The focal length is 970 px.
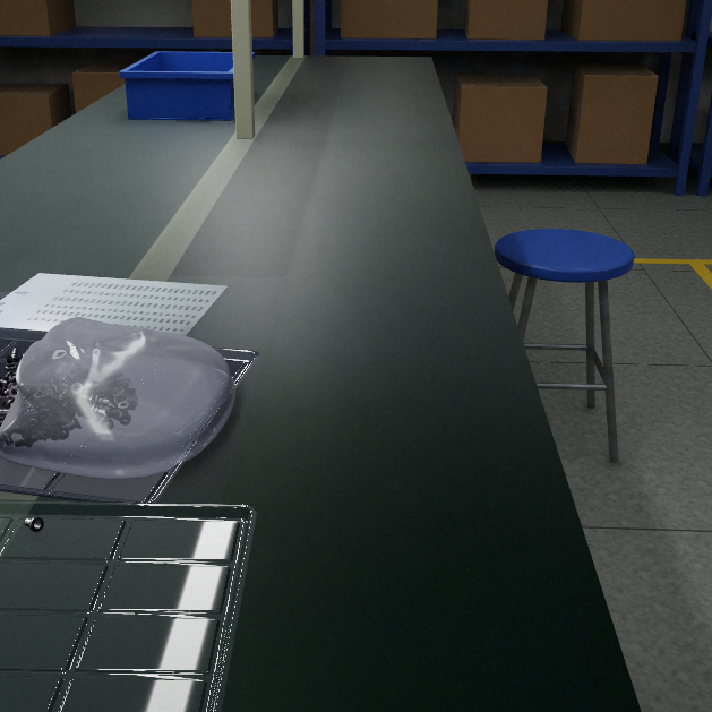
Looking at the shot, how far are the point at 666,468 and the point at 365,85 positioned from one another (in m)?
1.108

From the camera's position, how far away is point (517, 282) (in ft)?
7.347

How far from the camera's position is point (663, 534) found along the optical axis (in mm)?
1929

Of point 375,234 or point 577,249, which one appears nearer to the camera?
point 375,234

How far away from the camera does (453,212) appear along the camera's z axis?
1.268 meters

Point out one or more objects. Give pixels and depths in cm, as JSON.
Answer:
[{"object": "translucent plastic bag", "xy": [76, 394], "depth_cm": 64.3}, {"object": "stool", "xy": [573, 260], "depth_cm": 204.0}, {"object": "blue bin", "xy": [149, 82], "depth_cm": 181.0}]

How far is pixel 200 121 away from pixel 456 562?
142.3 centimetres

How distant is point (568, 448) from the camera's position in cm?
223.8

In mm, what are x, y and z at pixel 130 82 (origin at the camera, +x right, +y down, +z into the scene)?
(-425, -517, 1811)

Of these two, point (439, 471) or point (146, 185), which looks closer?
point (439, 471)

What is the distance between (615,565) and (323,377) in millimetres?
1213

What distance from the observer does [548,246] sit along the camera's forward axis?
2.128 meters

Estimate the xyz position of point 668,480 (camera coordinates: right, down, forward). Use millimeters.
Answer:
(679, 271, 2117)

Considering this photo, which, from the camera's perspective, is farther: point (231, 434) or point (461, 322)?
point (461, 322)

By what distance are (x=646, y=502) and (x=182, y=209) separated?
1241 mm

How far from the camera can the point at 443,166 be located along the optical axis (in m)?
1.503

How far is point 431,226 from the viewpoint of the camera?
120.5 cm

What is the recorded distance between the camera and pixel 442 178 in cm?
143.6
